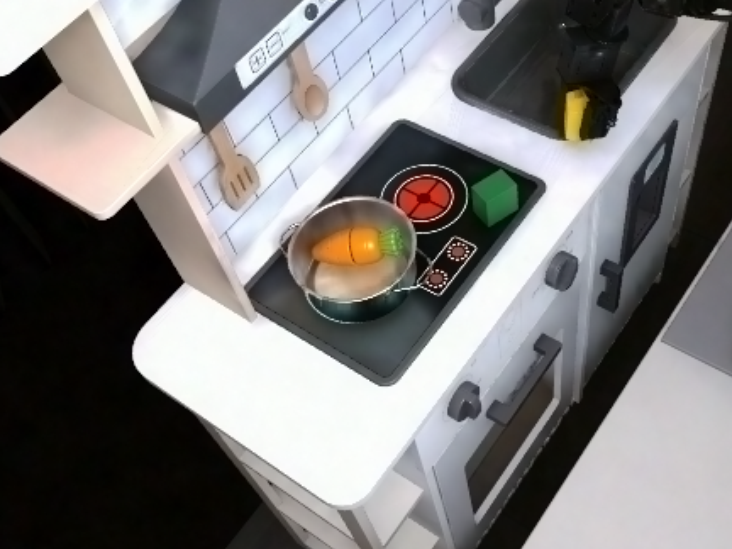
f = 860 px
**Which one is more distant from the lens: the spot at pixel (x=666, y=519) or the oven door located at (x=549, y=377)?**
the oven door located at (x=549, y=377)

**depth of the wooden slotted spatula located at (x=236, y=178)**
78.4 cm

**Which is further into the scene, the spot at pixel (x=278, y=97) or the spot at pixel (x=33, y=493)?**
the spot at pixel (x=33, y=493)

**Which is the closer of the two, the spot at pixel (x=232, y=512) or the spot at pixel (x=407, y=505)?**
the spot at pixel (x=407, y=505)

